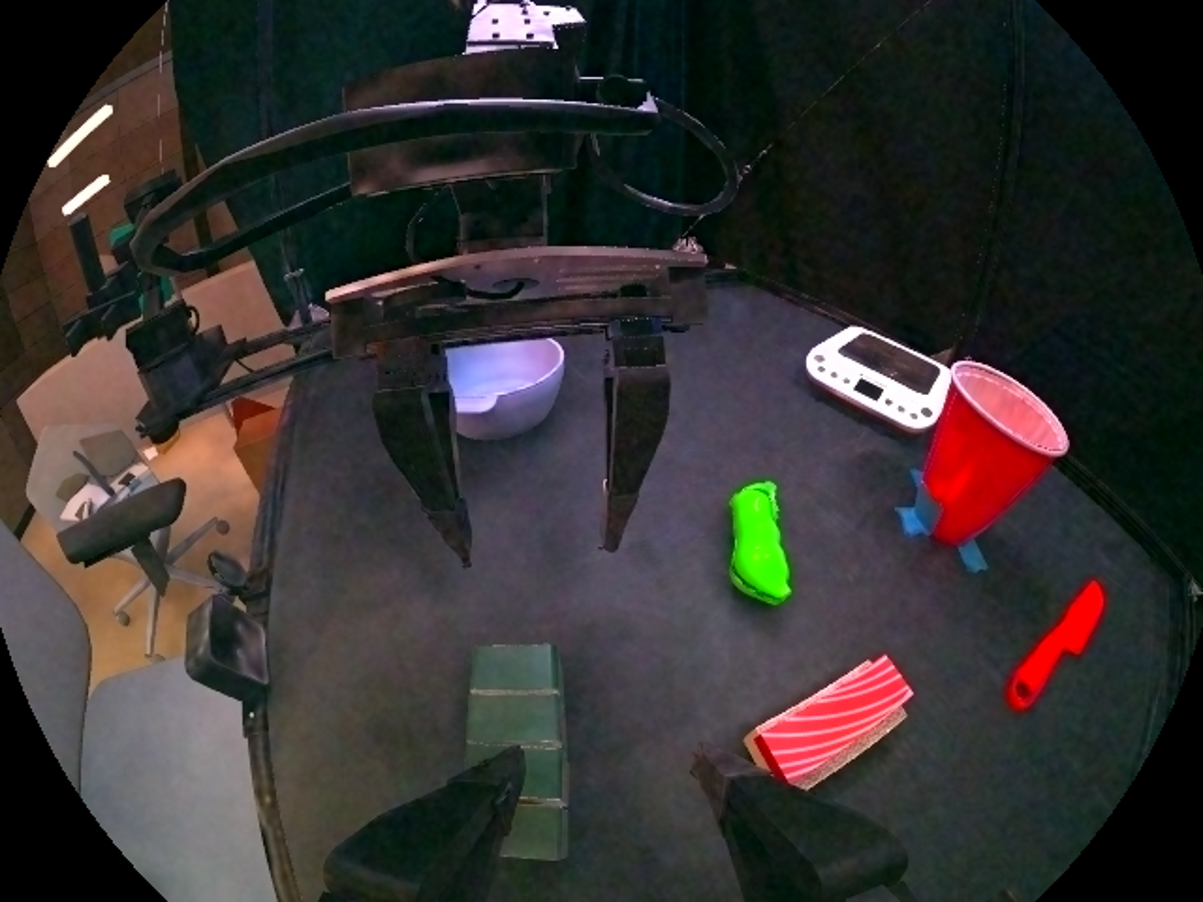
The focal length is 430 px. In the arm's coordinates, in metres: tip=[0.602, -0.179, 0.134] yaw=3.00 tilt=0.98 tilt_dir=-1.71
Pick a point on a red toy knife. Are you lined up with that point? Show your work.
Red toy knife: at (1044, 656)
Going straight down, the gripper lands at: (606, 777)
Offset right in the picture ≈ 0.288 m
Offset up in the picture ≈ 0.005 m
Picture right, in the arm's axes = (cos(yaw), sin(yaw)) = (cos(3.00), sin(3.00)) = (-0.990, 0.141)
Picture up, in the arm's axes = (-sin(yaw), cos(yaw)) = (-0.141, -0.990)
Move = offset right × picture right + offset up × picture up = 0.288 × (-0.990, 0.141) + 0.005 × (-0.141, -0.990) = (-0.286, 0.036) m
New position = tip + move = (0.602, -0.179) + (-0.286, 0.036) = (0.316, -0.143) m
Distance to move = √((-0.286)² + 0.036²) = 0.288 m
Lined up (within 0.02 m)? 0.288 ≥ 0.02, so no
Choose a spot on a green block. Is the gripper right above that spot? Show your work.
Green block: at (538, 677)
Going straight down, the gripper lands at: (606, 777)
Offset right in the picture ≈ -0.028 m
Offset up in the picture ≈ 0.035 m
Picture right, in the arm's axes = (cos(yaw), sin(yaw)) = (cos(3.00), sin(3.00)) = (-0.990, 0.141)
Picture up, in the arm's axes = (-sin(yaw), cos(yaw)) = (-0.141, -0.990)
Move = offset right × picture right + offset up × picture up = -0.028 × (-0.990, 0.141) + 0.035 × (-0.141, -0.990) = (0.023, -0.039) m
New position = tip + move = (0.602, -0.179) + (0.023, -0.039) = (0.625, -0.218) m
Distance to move = √(0.023² + (-0.039)²) = 0.045 m
Lined up (within 0.02 m)? 0.045 ≥ 0.02, so no
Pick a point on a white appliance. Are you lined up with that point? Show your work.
White appliance: at (882, 393)
Going straight down, the gripper lands at: (606, 777)
Offset right in the picture ≈ 0.269 m
Offset up in the picture ≈ 0.283 m
Picture right, in the arm's axes = (cos(yaw), sin(yaw)) = (cos(3.00), sin(3.00)) = (-0.990, 0.141)
Picture up, in the arm's axes = (-sin(yaw), cos(yaw)) = (-0.141, -0.990)
Move = offset right × picture right + offset up × picture up = 0.269 × (-0.990, 0.141) + 0.283 × (-0.141, -0.990) = (-0.306, -0.242) m
New position = tip + move = (0.602, -0.179) + (-0.306, -0.242) = (0.296, -0.421) m
Distance to move = √((-0.306)² + (-0.242)²) = 0.390 m
Lined up (within 0.02 m)? 0.390 ≥ 0.02, so no
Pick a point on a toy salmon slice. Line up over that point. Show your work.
Toy salmon slice: at (805, 728)
Going straight down, the gripper lands at: (606, 777)
Offset right in the picture ≈ 0.081 m
Offset up in the picture ≈ 0.007 m
Picture right, in the arm's axes = (cos(yaw), sin(yaw)) = (cos(3.00), sin(3.00)) = (-0.990, 0.141)
Picture up, in the arm's axes = (-sin(yaw), cos(yaw)) = (-0.141, -0.990)
Move = offset right × picture right + offset up × picture up = 0.081 × (-0.990, 0.141) + 0.007 × (-0.141, -0.990) = (-0.081, 0.004) m
New position = tip + move = (0.602, -0.179) + (-0.081, 0.004) = (0.521, -0.175) m
Distance to move = √((-0.081)² + 0.004²) = 0.081 m
Lined up before moving (within 0.02 m)? 0.081 ≥ 0.02, so no
